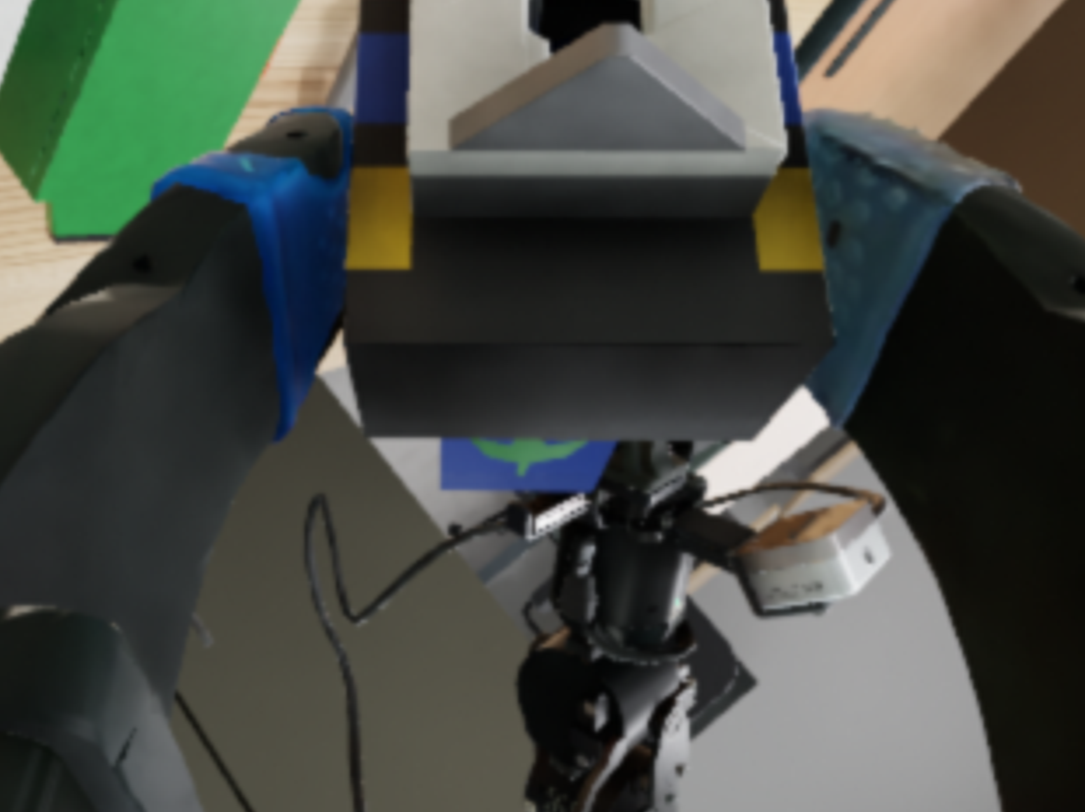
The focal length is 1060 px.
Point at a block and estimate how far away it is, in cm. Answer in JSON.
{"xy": [638, 187], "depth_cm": 9.4}
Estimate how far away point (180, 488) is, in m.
0.089
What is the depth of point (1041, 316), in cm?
8.0
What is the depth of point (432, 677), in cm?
123.8
